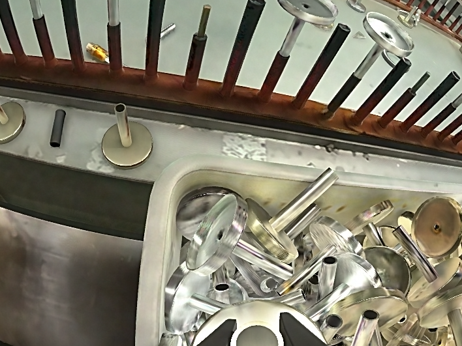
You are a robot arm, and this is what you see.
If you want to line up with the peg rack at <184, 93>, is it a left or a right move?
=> left
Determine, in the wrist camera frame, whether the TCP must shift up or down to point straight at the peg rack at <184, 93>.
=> up
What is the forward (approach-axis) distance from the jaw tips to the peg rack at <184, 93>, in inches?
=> 10.8
